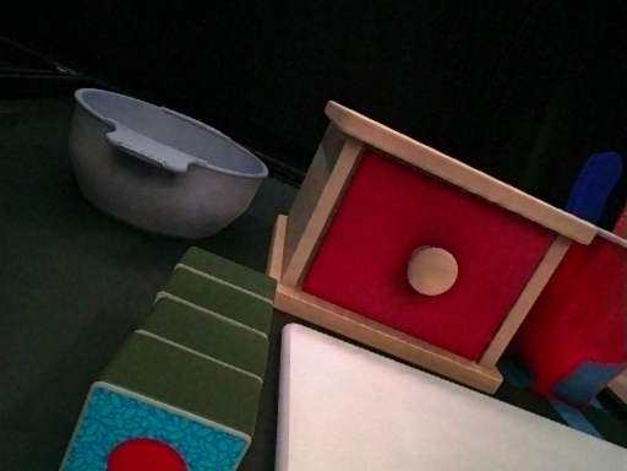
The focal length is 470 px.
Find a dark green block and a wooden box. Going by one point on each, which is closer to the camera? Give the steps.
Dark green block: pixel (259, 321), depth ≈ 15.2 cm
Wooden box: pixel (459, 281), depth ≈ 25.6 cm
Comparison: 15.2 < 25.6
Closer: dark green block
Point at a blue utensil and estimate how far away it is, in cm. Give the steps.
Position in the image: (594, 191)
Edges: (578, 176), (610, 192)
Apparent size = √((610 − 578)² + (192 − 176)²) = 36 px
Physical size ≈ 2.7 cm
Depth = focal length × physical size / apparent size = 470 × 2.7 / 36 = 35.2 cm
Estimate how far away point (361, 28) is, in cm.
52.6
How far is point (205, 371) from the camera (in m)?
0.12
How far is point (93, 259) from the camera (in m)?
0.22
